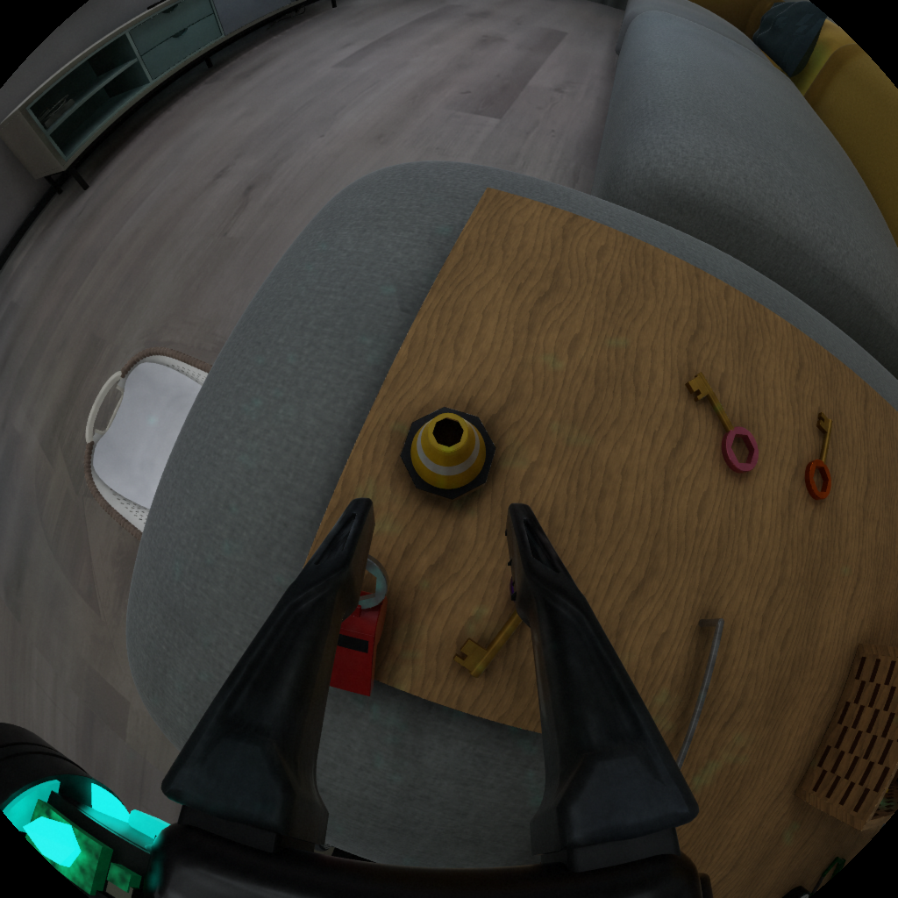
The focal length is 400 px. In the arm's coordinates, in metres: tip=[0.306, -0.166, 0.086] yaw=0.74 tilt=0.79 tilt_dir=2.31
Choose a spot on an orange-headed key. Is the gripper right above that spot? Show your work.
Orange-headed key: pixel (826, 424)
Spot straight below the gripper: (447, 522)
Gap right in the picture ~ 0.218 m
Gap up in the picture ~ 0.049 m
Picture right, in the arm's axes = (cos(yaw), sin(yaw)) = (cos(0.74), sin(0.74)) = (0.738, 0.674)
Picture up, in the arm's axes = (-sin(yaw), cos(yaw)) = (-0.674, 0.738)
Move = gap right * picture right + gap up * picture up = 0.218 * (0.738, 0.674) + 0.049 * (-0.674, 0.738) = (0.128, 0.183) m
New position = tip + move = (0.306, -0.166) + (0.128, 0.183) = (0.434, 0.017) m
Length of the move = sqrt(0.128**2 + 0.183**2) = 0.223 m
Lined up (within 0.02 m)? 0.223 >= 0.02, so no
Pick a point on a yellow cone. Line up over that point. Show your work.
Yellow cone: pixel (439, 477)
Spot straight below the gripper: (447, 522)
Gap right in the picture ~ -0.003 m
Gap up in the picture ~ 0.015 m
Picture right, in the arm's axes = (cos(yaw), sin(yaw)) = (cos(0.74), sin(0.74)) = (0.738, 0.674)
Picture up, in the arm's axes = (-sin(yaw), cos(yaw)) = (-0.674, 0.738)
Move = gap right * picture right + gap up * picture up = -0.003 * (0.738, 0.674) + 0.015 * (-0.674, 0.738) = (-0.012, 0.009) m
New position = tip + move = (0.306, -0.166) + (-0.012, 0.009) = (0.294, -0.157) m
Length of the move = sqrt((-0.012)**2 + 0.009**2) = 0.015 m
Lined up already (within 0.02 m)? 0.015 < 0.02, so yes
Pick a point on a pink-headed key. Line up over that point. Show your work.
Pink-headed key: pixel (737, 431)
Spot straight below the gripper: (447, 522)
Gap right in the picture ~ 0.137 m
Gap up in the picture ~ 0.040 m
Picture right, in the arm's axes = (cos(yaw), sin(yaw)) = (cos(0.74), sin(0.74)) = (0.738, 0.674)
Picture up, in the arm's axes = (-sin(yaw), cos(yaw)) = (-0.674, 0.738)
Move = gap right * picture right + gap up * picture up = 0.137 * (0.738, 0.674) + 0.040 * (-0.674, 0.738) = (0.074, 0.122) m
New position = tip + move = (0.306, -0.166) + (0.074, 0.122) = (0.380, -0.044) m
Length of the move = sqrt(0.074**2 + 0.122**2) = 0.143 m
Lined up already (within 0.02 m)? 0.143 >= 0.02, so no
